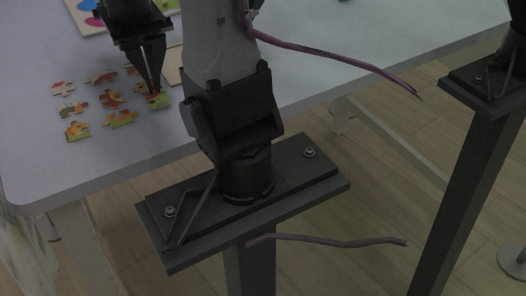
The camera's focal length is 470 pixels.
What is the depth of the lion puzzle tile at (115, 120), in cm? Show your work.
True size ≈ 5.0 cm
Endpoints: (101, 125), (138, 112)
Apparent size = √((138 − 101)² + (125 − 112)²) = 39 px
Distance = focal length × true size / apparent size = 470 × 5.0 / 39 = 60.3 cm
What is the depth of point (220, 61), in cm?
40.3
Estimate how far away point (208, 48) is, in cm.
39.3
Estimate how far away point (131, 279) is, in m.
1.29
